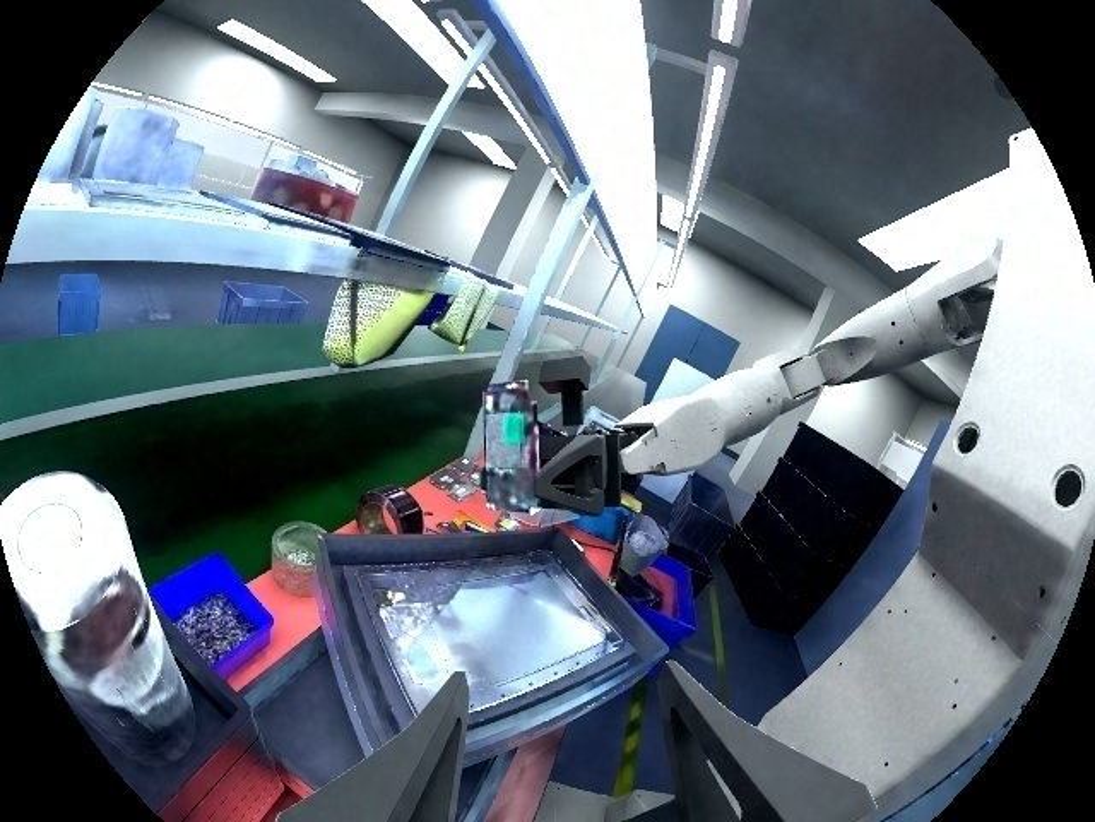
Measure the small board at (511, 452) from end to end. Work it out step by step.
Physical size ≈ 9.4 cm
Opposite edges: (509, 382), (513, 511)
Size in the image = √((513 − 509)² + (511 − 382)²) = 129 px
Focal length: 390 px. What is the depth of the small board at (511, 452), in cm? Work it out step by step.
Distance = focal length × physical size ÷ size in the image = 390 × 9.4 ÷ 129 = 28.4 cm
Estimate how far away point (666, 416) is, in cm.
44.6
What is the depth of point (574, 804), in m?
0.595
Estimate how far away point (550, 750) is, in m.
0.353
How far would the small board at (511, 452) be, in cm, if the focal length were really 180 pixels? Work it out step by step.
Distance = focal length × physical size ÷ size in the image = 180 × 9.4 ÷ 129 = 13.1 cm
